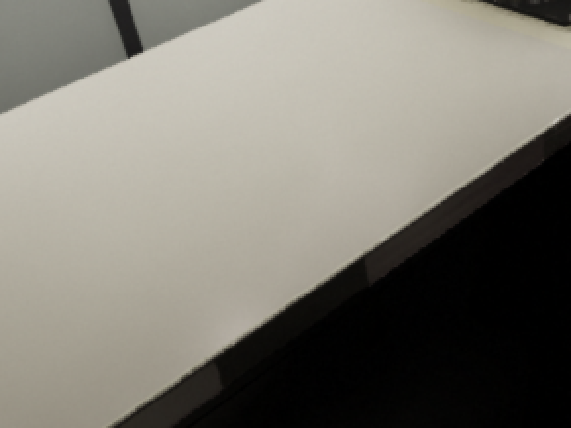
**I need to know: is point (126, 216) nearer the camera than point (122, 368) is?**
Nope

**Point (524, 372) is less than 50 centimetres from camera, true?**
Nope

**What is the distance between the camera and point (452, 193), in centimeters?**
I'd estimate 77.2 centimetres.

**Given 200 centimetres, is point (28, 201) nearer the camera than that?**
Yep

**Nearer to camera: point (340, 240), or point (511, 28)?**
Point (340, 240) sits closer.

